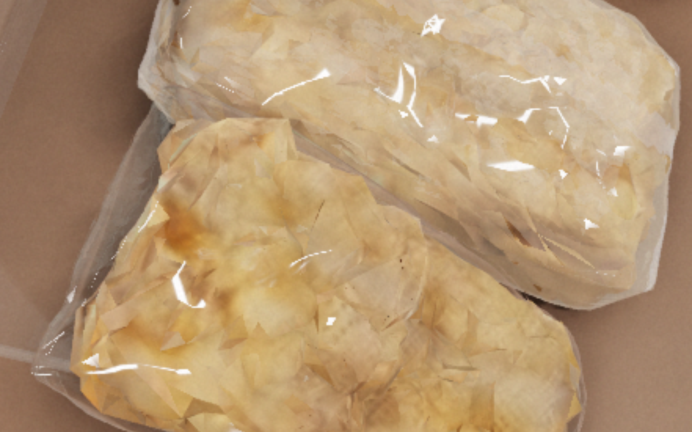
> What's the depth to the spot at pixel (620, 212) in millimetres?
291 mm.
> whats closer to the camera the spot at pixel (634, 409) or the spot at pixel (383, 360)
The spot at pixel (383, 360).
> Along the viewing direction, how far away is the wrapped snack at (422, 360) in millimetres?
248 mm.
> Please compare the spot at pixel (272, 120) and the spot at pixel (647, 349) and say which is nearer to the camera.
The spot at pixel (272, 120).
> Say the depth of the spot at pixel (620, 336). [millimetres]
306 mm.
